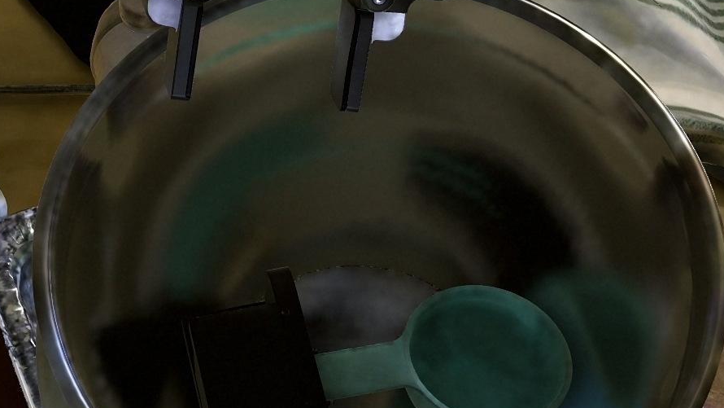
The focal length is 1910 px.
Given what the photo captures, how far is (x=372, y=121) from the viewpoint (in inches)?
32.56

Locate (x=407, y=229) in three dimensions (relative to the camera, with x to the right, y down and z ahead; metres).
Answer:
(0.020, 0.011, 0.848)

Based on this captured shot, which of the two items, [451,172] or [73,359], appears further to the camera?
[451,172]

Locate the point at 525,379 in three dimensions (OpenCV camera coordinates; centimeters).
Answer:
(7.0, 7.5, 82.1)

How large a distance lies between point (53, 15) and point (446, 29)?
48.2cm

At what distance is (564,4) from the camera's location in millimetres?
1197

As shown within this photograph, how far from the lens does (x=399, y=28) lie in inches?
26.12

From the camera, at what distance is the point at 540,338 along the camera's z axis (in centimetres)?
81.7

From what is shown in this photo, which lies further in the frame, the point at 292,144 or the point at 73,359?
the point at 292,144

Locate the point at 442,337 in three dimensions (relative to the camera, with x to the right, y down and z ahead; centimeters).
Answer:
(3.5, 5.8, 82.3)

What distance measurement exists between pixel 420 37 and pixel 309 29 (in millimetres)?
47

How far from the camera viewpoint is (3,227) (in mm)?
892

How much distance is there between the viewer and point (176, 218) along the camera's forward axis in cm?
80.9

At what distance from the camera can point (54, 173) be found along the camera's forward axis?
0.706m

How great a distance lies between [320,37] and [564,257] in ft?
0.465

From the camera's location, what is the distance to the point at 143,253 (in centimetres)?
79.7

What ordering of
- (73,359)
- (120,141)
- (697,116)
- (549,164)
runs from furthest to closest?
(697,116)
(549,164)
(120,141)
(73,359)

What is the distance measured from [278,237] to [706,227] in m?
0.208

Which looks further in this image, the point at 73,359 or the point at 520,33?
the point at 520,33

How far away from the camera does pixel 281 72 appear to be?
79.7cm

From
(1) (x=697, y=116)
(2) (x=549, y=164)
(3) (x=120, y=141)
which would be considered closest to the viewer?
(3) (x=120, y=141)

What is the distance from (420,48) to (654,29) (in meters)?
0.428

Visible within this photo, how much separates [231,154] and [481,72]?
4.42 inches
